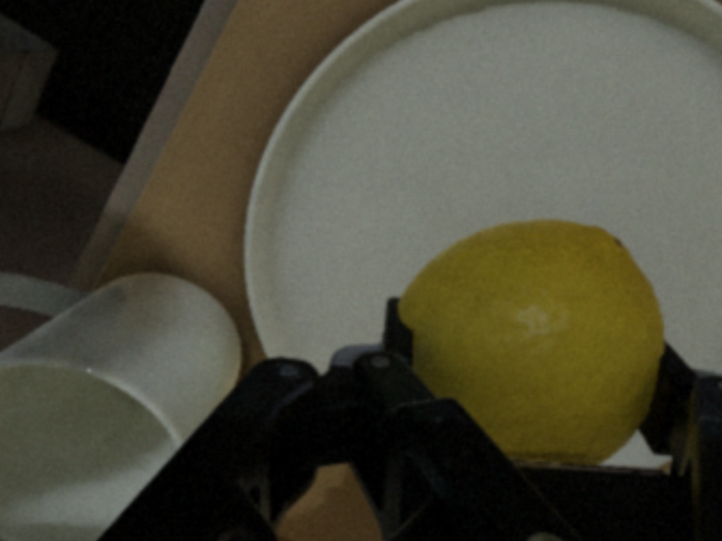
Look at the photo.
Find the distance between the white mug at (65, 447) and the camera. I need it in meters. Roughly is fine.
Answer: 0.26 meters
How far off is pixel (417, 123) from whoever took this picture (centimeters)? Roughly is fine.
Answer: 25 centimeters
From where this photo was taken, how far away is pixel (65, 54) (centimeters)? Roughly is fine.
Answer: 96 centimeters
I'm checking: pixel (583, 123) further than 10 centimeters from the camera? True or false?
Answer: True
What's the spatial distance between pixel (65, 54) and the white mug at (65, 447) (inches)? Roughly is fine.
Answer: 35 inches
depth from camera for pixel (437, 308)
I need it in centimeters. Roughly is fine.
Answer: 13 centimeters
